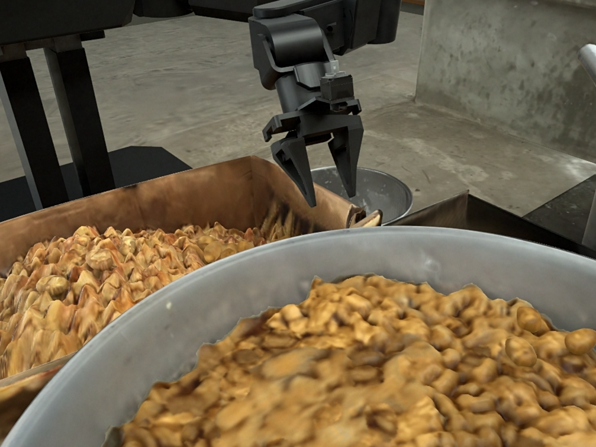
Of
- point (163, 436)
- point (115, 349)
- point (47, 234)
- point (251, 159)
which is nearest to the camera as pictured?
point (163, 436)

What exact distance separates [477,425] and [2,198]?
45.33 inches

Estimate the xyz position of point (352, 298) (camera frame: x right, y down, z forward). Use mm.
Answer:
(56, 77, 553)

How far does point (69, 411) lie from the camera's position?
1.356 feet

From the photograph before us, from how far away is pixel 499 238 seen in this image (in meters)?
0.582

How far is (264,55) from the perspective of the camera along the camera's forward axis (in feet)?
1.928

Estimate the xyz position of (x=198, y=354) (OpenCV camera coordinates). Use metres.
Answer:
(-0.094, 0.125, 0.508)

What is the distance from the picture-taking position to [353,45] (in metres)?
0.750

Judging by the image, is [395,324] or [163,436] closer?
[163,436]

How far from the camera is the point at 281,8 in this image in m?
0.624

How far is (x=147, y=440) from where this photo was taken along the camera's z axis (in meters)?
0.421

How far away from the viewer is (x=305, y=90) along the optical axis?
1.903 feet

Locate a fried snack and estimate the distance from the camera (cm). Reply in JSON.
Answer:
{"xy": [524, 320], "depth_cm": 52.6}

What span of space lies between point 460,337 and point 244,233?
464 millimetres

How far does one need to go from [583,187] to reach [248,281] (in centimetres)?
76.6

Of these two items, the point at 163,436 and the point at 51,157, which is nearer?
the point at 163,436

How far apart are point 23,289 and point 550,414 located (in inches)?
21.73

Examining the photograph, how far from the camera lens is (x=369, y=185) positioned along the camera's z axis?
133.2 cm
